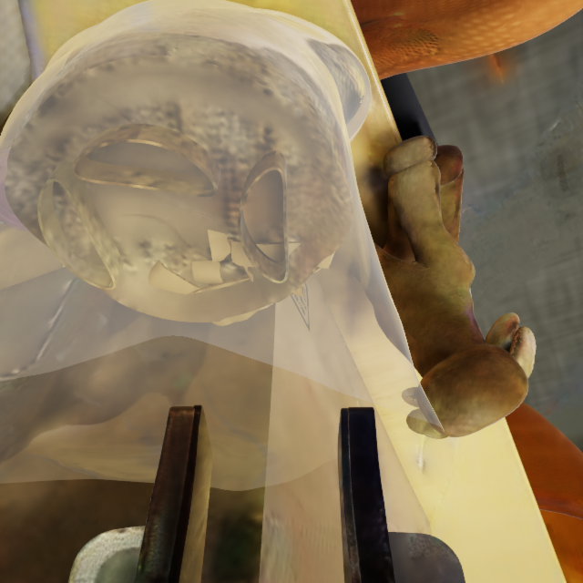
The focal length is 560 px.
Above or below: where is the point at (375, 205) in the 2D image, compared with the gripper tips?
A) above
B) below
A)
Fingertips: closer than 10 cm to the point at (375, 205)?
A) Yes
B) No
B)
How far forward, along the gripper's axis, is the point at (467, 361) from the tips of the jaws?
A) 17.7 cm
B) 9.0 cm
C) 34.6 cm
B)
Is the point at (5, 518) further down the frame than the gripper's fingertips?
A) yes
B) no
A)
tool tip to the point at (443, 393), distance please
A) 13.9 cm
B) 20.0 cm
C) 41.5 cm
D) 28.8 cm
A)
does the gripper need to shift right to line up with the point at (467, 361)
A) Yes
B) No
A)
